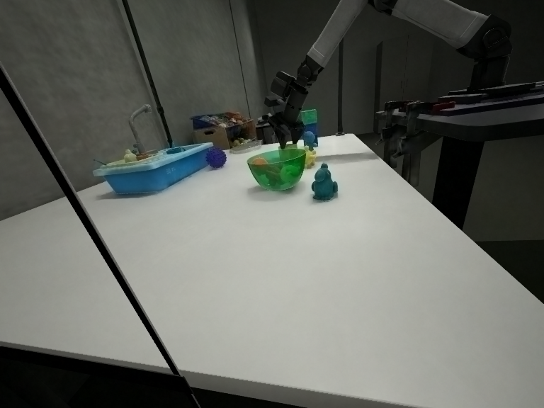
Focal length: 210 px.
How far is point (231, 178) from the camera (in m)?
0.705
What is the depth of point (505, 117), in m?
0.366
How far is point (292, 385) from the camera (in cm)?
15.8
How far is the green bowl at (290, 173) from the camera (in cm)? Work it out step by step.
Actual size: about 12.7 cm
Opposite edges: (253, 175), (304, 165)
Apparent size = sqrt((304 - 253)^2 + (175 - 165)^2) = 52 px
Distance = focal length * actual size / apparent size = 210 * 12.7 / 52 = 51.3 cm
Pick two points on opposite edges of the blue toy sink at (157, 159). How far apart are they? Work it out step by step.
Actual size: about 41.9 cm
Opposite edges: (103, 175), (212, 143)
Apparent size = sqrt((212 - 103)^2 + (175 - 143)^2) = 114 px
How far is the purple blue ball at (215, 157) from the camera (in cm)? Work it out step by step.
Actual size: about 8.5 cm
Opposite edges: (205, 157), (226, 157)
Apparent size = 226 - 205 = 21 px
Distance = focal length * actual size / apparent size = 210 * 8.5 / 21 = 85.0 cm
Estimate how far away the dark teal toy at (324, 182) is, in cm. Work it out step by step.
Actual size: about 7.5 cm
Opposite edges: (324, 163), (324, 199)
Apparent size = 199 - 163 = 36 px
Distance = focal length * actual size / apparent size = 210 * 7.5 / 36 = 43.8 cm
